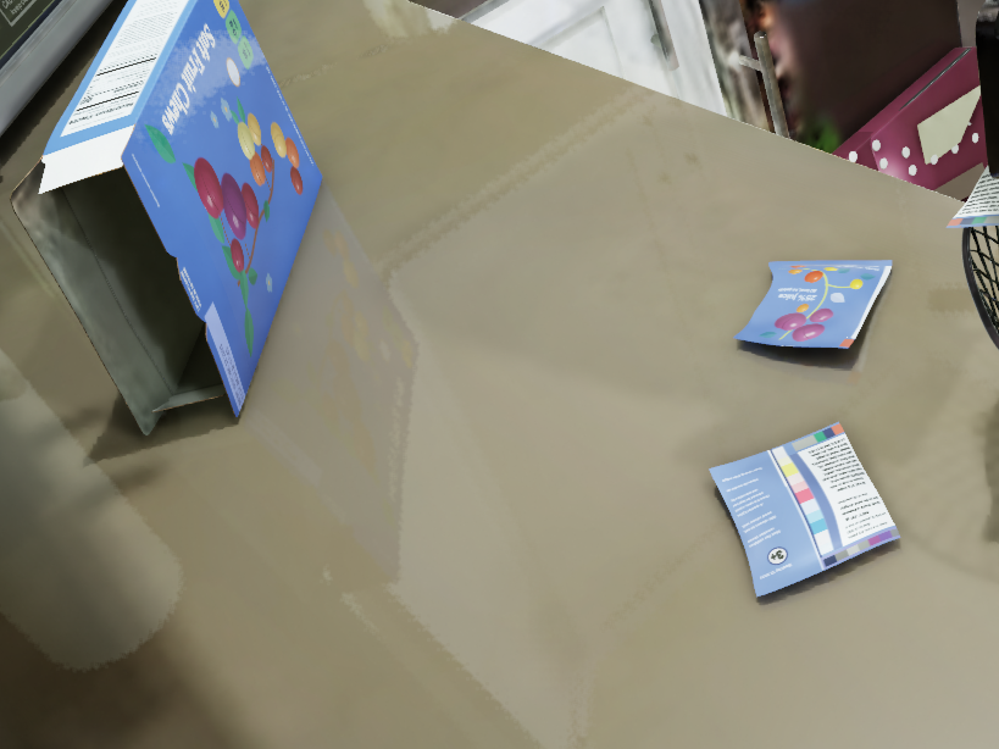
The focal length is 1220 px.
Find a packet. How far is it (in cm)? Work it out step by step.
Position in the image: (810, 517)
Opposite edges: (738, 531), (870, 481)
Size in pixels = sqrt((870 - 738)**2 + (531 - 481)**2) = 141 px
Real size ~ 6.3 cm
Distance from the camera = focal length * real size / size in pixels = 1220 * 6.3 / 141 = 54.5 cm
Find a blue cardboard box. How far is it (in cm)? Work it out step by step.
Position in the image: (228, 193)
Opposite edges: (99, 50), (253, 373)
Size in pixels = sqrt((253 - 99)**2 + (373 - 50)**2) = 358 px
Real size ~ 20.2 cm
Distance from the camera = focal length * real size / size in pixels = 1220 * 20.2 / 358 = 68.8 cm
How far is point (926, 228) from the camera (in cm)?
67.3
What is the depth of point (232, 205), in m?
0.71
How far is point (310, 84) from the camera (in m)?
1.01
